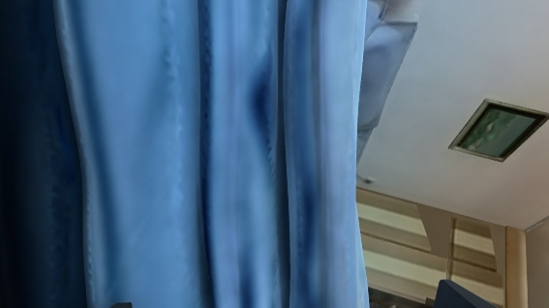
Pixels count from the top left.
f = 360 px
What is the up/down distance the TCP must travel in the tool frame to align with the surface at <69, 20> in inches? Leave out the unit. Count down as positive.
-3.1
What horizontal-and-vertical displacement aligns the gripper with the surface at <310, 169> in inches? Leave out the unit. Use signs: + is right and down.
[+0.2, -1.5]
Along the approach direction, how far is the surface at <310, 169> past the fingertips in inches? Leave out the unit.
0.5
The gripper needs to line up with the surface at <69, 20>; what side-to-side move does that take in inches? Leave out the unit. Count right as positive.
-2.0
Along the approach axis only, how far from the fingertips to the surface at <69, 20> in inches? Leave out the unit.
0.3
